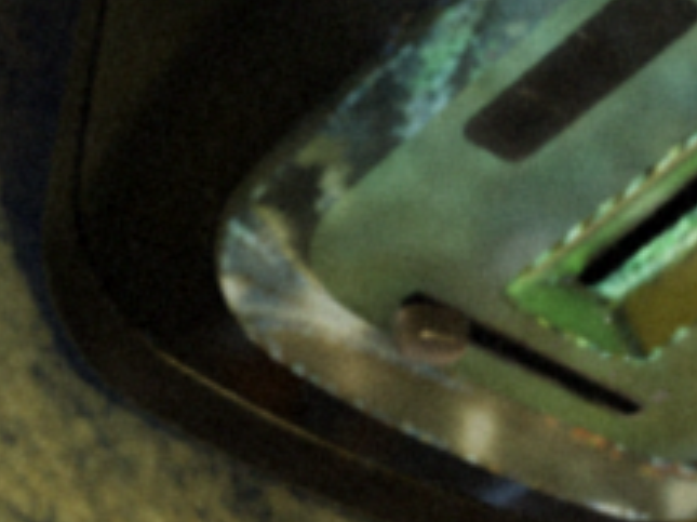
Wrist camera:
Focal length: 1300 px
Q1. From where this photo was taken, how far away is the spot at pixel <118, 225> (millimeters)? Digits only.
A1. 234

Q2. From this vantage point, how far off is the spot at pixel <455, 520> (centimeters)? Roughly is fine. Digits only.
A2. 27

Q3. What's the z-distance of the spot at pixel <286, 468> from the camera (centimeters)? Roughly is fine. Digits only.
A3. 26

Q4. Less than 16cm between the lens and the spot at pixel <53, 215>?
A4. No.

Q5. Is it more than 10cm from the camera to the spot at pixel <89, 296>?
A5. Yes.

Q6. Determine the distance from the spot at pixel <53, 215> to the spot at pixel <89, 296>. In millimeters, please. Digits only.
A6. 23

